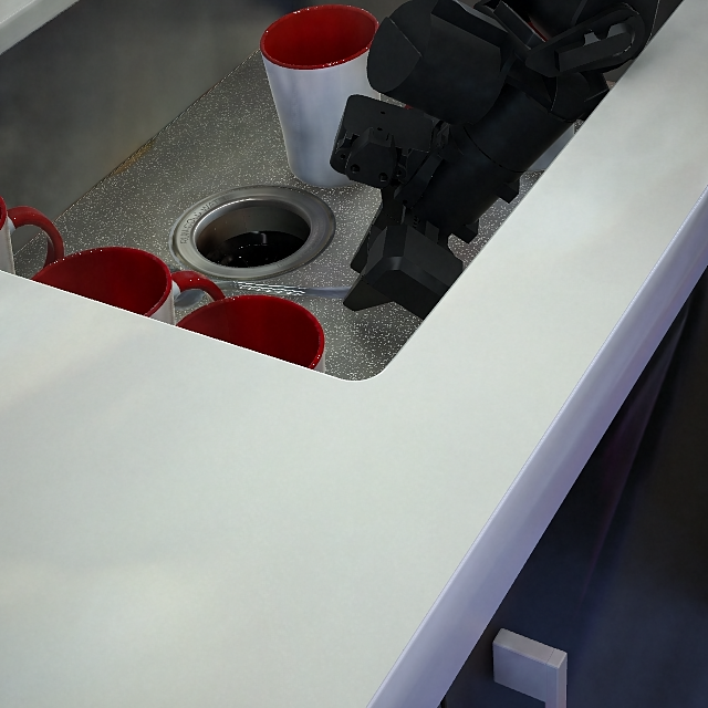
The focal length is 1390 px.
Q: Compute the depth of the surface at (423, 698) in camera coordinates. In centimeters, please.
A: 54.6 cm
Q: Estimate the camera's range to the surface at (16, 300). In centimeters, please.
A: 70.3 cm
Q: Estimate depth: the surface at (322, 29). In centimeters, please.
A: 106.3 cm
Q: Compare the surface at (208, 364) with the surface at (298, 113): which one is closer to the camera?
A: the surface at (208, 364)
